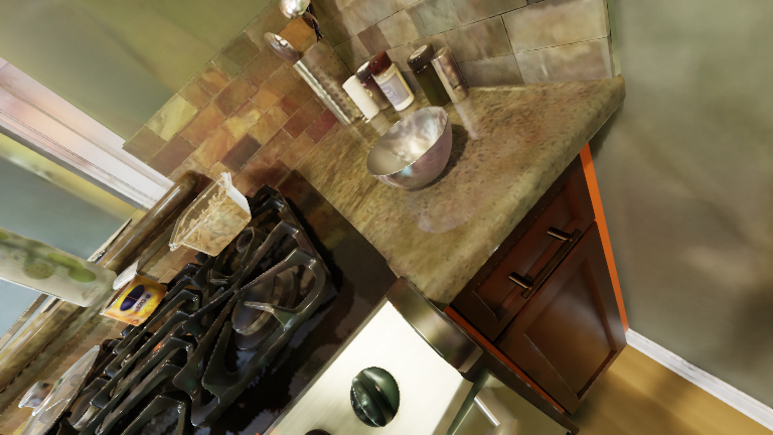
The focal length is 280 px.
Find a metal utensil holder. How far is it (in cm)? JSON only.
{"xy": [324, 61], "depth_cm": 61.8}
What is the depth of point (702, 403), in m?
0.703
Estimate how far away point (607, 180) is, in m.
0.425
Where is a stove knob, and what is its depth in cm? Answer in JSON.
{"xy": [381, 405], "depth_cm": 23.7}
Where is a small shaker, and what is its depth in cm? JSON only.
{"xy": [456, 92], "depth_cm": 43.7}
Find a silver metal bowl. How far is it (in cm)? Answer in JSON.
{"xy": [389, 161], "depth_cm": 40.5}
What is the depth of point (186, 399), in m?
0.345
